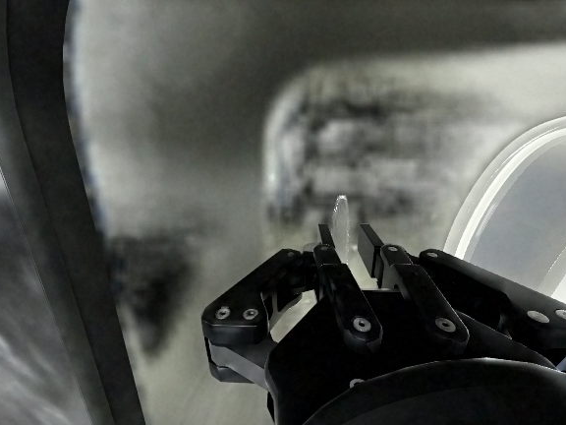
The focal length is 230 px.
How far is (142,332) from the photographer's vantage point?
0.074 metres

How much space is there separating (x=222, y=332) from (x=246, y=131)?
10.2cm

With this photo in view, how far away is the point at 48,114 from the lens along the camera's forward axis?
0.047 metres

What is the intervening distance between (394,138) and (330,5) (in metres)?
0.095

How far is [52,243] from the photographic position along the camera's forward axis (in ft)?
0.163

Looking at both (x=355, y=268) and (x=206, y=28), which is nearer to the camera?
(x=206, y=28)

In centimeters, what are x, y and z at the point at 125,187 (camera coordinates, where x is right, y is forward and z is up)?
(-4.2, 6.4, 0.7)

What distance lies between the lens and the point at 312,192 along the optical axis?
0.585 feet

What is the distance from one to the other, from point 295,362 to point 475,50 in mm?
163

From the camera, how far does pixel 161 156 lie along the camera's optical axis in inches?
2.99

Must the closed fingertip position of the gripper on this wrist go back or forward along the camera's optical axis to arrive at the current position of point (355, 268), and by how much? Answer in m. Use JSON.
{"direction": "forward", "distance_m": 0.020}

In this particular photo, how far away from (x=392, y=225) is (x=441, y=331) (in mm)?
116

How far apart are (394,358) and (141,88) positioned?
0.104 m

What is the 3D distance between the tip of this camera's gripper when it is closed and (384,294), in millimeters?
79

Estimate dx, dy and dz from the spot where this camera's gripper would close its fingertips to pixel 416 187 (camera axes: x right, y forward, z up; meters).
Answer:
(0.051, -0.009, 0.036)

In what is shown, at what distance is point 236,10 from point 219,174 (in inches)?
2.39

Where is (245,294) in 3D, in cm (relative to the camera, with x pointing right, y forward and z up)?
(-1.4, 9.2, -3.2)

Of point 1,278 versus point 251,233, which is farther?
point 251,233

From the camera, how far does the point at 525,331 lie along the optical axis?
0.239 ft

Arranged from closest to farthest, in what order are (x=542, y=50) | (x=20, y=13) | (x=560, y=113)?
(x=20, y=13), (x=542, y=50), (x=560, y=113)

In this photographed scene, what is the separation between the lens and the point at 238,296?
0.091 m

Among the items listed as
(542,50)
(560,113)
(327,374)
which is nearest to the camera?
(327,374)

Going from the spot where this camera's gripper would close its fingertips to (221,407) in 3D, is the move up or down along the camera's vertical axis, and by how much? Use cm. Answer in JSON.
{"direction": "down", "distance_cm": 9.3}

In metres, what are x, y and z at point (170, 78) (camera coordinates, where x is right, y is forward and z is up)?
(-0.034, 0.073, 0.041)

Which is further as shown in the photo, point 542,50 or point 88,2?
point 542,50

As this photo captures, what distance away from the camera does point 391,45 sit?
115mm

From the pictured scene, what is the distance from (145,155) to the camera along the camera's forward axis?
0.070 meters
